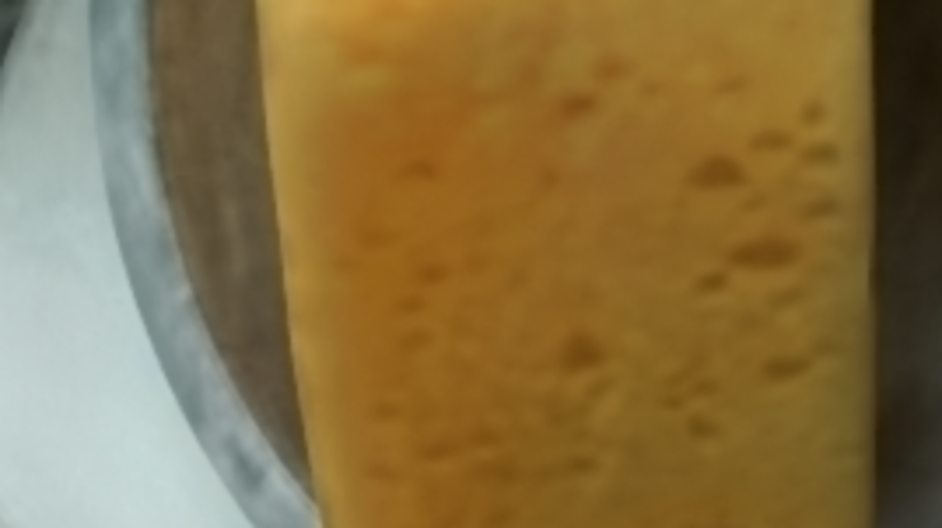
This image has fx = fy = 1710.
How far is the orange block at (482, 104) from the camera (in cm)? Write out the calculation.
Real span ≈ 5.2 cm
Opposite edges: (266, 108), (871, 98)
Span in the image = √((871 - 266)² + (108 - 98)²) = 605 px
Distance from the camera = focal length · real span / span in the image = 1710 · 5.2 / 605 = 14.7 cm
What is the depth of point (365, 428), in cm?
16.7
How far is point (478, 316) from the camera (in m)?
0.16
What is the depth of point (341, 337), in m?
0.16
